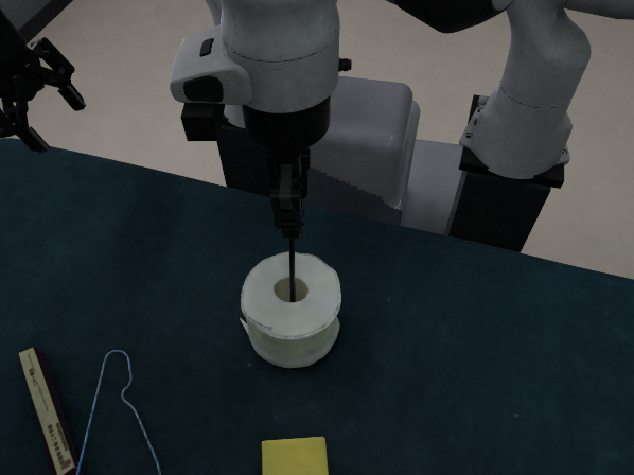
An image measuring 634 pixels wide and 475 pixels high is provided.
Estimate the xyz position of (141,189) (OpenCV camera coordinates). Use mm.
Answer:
(-323, -89, 919)

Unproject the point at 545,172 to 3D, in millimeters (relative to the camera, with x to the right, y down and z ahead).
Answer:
(393, -113, 907)

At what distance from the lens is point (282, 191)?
42.7 centimetres

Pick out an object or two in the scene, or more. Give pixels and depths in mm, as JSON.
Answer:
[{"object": "white roll", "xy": [314, 308], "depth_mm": 649}, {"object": "dark red long box", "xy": [31, 365], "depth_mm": 679}]

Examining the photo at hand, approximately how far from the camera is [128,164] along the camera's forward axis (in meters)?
0.958

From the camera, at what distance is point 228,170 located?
3.669 feet

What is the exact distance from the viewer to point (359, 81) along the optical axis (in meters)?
1.056

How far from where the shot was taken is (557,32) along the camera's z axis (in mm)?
738

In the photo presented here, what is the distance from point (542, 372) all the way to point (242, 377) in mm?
399

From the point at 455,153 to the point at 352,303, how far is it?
0.846 metres

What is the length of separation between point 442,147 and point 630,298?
2.621 ft

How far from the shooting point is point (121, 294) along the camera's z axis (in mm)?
782

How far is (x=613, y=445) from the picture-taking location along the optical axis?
64.9cm

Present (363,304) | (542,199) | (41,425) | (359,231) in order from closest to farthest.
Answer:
(41,425), (363,304), (359,231), (542,199)

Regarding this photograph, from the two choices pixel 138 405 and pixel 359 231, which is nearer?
pixel 138 405

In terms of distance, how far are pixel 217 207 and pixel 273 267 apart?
0.252 meters

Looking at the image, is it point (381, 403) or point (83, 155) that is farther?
point (83, 155)

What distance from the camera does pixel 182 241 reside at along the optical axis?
2.771 ft
